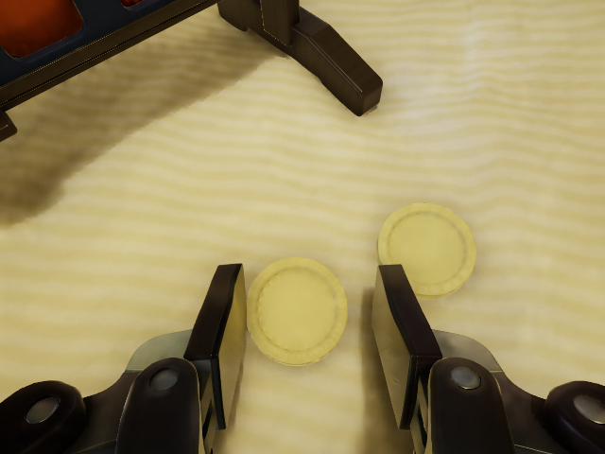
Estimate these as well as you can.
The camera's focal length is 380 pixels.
Input: Compute the norm of the vector from the surface at (442, 178) to the yellow chip located at (303, 323).
Output: about 8 cm
Input: how far away is the surface at (111, 418) from the surface at (551, 373)
Output: about 11 cm
Input: How far is the surface at (111, 418) from where the picture was taken?
Output: about 7 cm
Input: Between the surface at (603, 181) and the surface at (282, 411), how far is it?
Output: about 13 cm
Input: What's the camera's distance to the yellow chip located at (303, 323)?
Output: about 12 cm
Input: How far is the surface at (551, 373) from me, looking through this camera?
Output: about 11 cm
Input: How far away from the viewer does the surface at (357, 23) sit?
Output: about 19 cm
Input: what's the real distance the surface at (20, 16) to the surface at (357, 23)
Output: about 14 cm
